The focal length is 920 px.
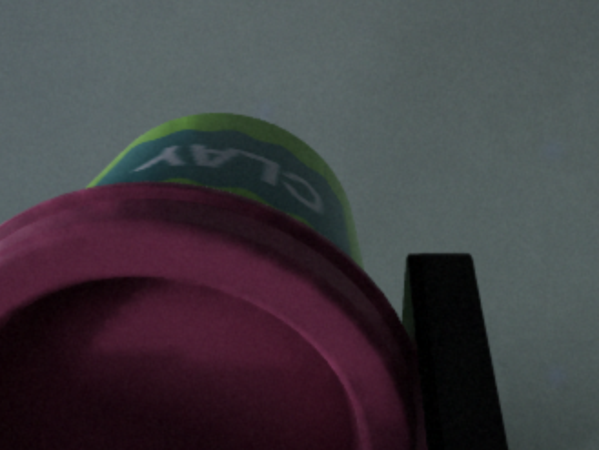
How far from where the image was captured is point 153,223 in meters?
0.079

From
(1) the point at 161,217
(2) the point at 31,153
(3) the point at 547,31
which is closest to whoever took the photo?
(1) the point at 161,217

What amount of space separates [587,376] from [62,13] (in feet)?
0.620

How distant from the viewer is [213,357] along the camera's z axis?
3.46 inches

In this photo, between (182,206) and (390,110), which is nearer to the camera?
(182,206)

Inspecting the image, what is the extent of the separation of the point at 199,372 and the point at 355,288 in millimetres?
17

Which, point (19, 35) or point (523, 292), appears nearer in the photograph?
point (19, 35)

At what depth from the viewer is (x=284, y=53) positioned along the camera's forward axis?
247mm

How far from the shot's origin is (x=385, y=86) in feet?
0.820

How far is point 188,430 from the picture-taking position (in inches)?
3.59

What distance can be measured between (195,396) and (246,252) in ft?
0.062

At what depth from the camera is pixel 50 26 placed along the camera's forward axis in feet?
0.812

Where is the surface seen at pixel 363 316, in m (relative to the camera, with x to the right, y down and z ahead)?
(0.006, 0.008, 0.082)

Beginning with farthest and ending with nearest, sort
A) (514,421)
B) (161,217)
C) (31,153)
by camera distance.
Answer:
(514,421)
(31,153)
(161,217)

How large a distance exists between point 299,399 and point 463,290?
0.019 m

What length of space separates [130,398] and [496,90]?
0.181m

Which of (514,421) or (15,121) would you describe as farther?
(514,421)

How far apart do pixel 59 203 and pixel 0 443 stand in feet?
0.087

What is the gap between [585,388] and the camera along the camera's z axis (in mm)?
289

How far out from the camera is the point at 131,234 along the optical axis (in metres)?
0.078

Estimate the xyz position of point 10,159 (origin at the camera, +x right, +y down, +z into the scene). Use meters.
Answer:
(-0.082, -0.018, 0.265)

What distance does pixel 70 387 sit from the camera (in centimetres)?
9.0

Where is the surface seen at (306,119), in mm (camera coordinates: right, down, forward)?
(2, -29, 255)
